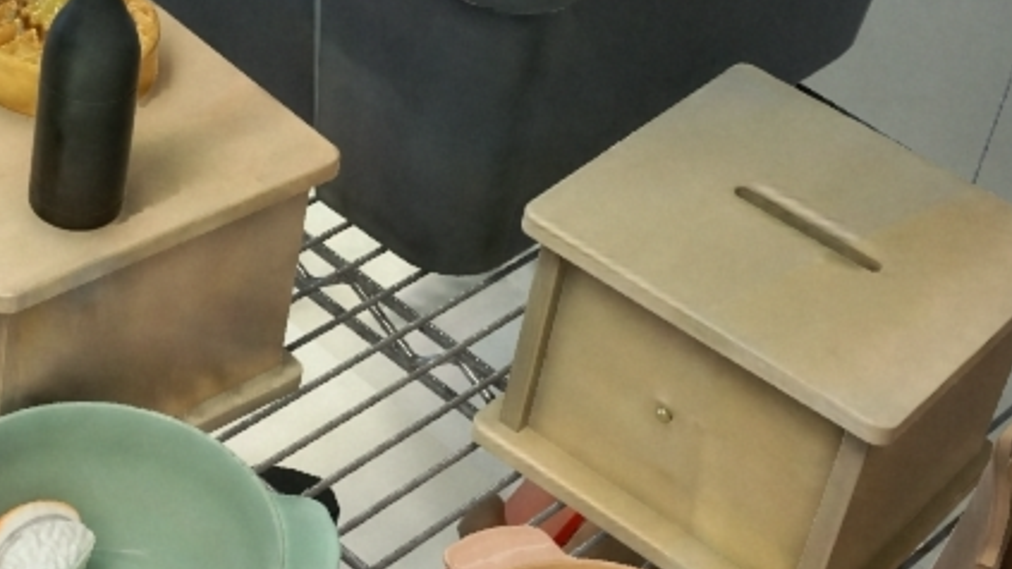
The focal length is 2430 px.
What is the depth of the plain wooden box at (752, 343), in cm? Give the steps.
Actual span ≈ 18.2 cm
Opposite edges: (639, 554), (868, 128)
Span in pixels = √((868 - 639)² + (554 - 128)²) = 484 px
Distance from the camera = focal length · actual span / span in pixels = 2430 · 18.2 / 484 = 91.4 cm
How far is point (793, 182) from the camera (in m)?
0.882
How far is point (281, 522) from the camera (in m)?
0.779
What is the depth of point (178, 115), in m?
0.865
